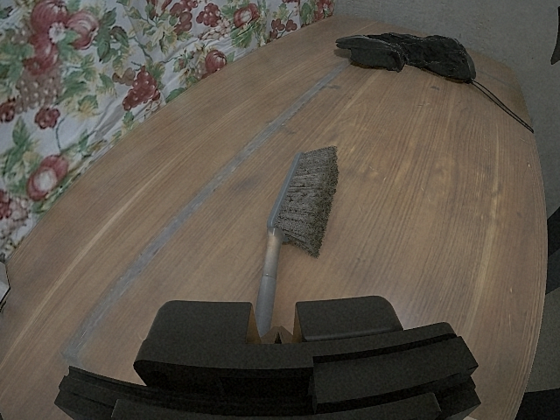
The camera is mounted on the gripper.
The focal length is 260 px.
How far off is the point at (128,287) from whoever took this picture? 26.6 centimeters
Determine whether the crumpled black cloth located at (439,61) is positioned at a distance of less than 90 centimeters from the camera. yes
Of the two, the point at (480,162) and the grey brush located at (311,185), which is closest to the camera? the grey brush located at (311,185)
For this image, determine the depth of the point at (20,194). 30.4 centimeters
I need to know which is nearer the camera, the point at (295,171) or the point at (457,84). the point at (295,171)
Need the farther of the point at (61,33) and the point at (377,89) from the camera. the point at (377,89)
